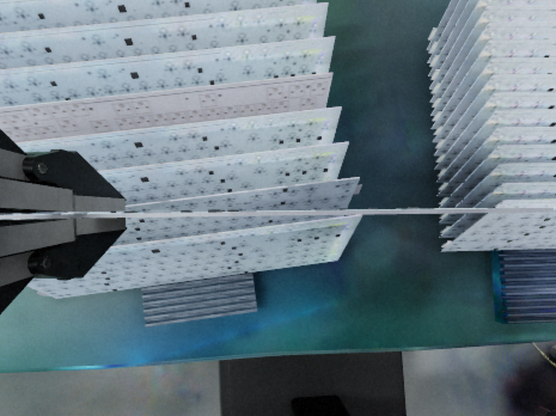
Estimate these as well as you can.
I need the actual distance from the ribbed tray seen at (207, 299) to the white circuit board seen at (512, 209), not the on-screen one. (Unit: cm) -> 36.3
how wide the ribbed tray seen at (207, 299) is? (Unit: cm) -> 5.1
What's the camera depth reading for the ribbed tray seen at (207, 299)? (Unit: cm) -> 42.5
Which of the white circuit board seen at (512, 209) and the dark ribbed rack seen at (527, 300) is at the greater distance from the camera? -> dark ribbed rack
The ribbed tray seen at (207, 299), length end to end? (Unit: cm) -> 14.4
